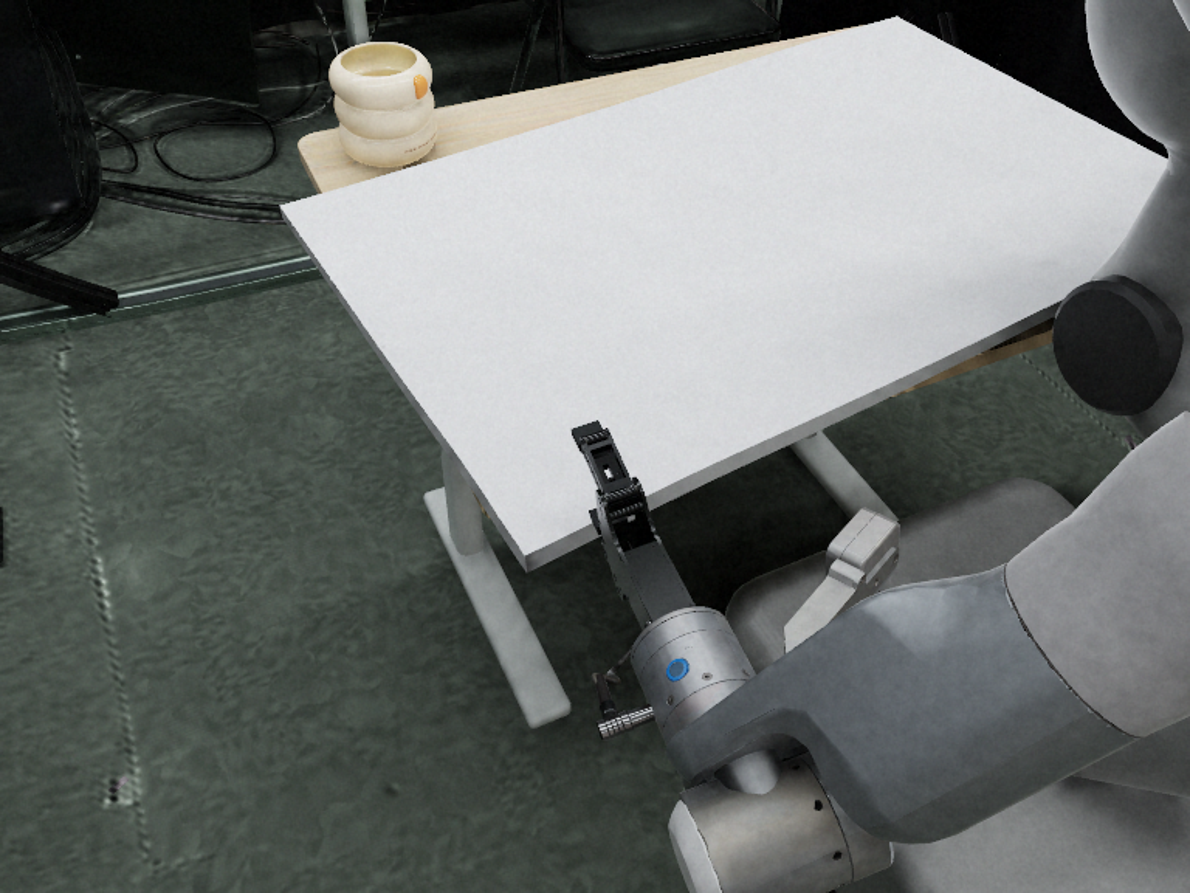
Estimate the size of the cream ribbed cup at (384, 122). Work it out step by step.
True span ≈ 13.5 cm
Edges: (377, 41), (388, 167)
Span in pixels = √((388 - 377)² + (167 - 41)²) = 126 px
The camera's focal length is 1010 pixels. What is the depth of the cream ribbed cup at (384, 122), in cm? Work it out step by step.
Distance = focal length · true span / span in pixels = 1010 · 13.5 / 126 = 108.2 cm
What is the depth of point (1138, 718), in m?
0.34
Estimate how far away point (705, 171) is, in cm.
101.6
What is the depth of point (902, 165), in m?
1.02
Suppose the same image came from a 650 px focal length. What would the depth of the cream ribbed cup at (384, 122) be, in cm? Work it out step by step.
Distance = focal length · true span / span in pixels = 650 · 13.5 / 126 = 69.6 cm
